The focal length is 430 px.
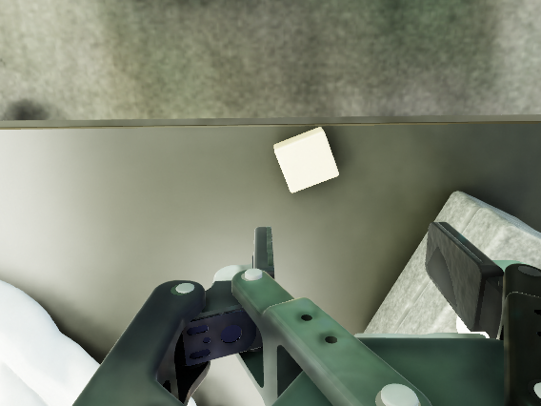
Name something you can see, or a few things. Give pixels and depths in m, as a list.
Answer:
- yellow block [309,161]: 0.258 m

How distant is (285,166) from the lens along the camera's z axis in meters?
0.26

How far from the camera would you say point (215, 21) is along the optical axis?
92.1 centimetres

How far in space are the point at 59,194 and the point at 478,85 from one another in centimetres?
95.6

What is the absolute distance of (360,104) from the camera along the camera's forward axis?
3.216 feet

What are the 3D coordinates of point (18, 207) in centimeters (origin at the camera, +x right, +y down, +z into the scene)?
(-16.6, 0.3, 28.4)

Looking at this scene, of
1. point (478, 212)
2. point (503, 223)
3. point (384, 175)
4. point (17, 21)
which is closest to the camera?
point (503, 223)

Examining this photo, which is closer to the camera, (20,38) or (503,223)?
(503,223)

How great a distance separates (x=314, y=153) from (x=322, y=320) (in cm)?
17.5

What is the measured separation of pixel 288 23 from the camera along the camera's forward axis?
0.92 m

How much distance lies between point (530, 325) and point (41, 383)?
29.8 centimetres

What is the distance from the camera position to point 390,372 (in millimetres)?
76

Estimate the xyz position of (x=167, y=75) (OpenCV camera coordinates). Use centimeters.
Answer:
(-23.0, -28.3, 95.7)

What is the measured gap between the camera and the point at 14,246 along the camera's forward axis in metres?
0.29

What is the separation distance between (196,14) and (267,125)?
2.475 ft

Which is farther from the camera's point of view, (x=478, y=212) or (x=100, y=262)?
(x=100, y=262)

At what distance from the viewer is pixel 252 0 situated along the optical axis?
0.91 meters

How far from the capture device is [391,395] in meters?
0.07
